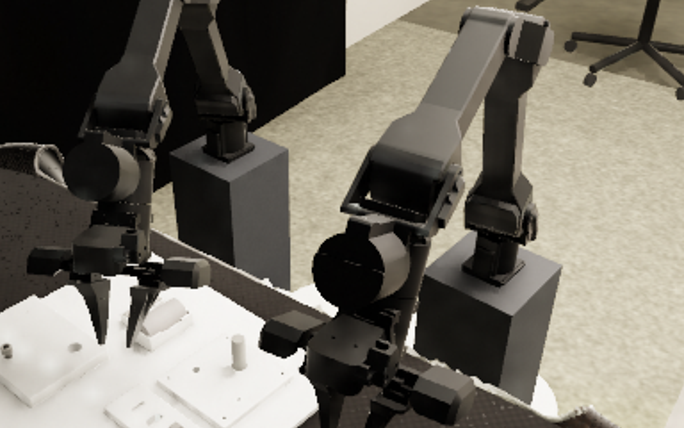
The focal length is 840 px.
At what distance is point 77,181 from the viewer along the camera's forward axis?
31.41 inches

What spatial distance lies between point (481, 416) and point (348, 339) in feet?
1.033

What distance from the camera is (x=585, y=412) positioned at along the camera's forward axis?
0.892 metres

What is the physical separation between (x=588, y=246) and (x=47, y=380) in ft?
6.513

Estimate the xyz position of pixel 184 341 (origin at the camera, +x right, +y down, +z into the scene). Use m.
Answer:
(-0.188, 0.152, 0.989)

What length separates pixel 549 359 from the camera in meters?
2.148

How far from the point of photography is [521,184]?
101.8cm

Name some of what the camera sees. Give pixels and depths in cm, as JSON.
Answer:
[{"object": "large grey cylinder", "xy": [166, 318], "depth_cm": 98.1}]

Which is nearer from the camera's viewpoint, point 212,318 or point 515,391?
point 212,318

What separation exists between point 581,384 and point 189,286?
57.95 inches

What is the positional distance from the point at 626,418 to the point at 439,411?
149.1cm

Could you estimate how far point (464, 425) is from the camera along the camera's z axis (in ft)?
2.940

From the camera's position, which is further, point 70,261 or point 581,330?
point 581,330

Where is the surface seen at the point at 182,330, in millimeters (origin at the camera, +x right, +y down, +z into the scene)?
(-192, 141, 1001)

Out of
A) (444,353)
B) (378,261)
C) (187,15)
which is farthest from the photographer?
(444,353)

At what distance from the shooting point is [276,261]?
1.496 m

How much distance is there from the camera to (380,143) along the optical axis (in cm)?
67.7

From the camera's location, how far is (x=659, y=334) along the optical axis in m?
2.241
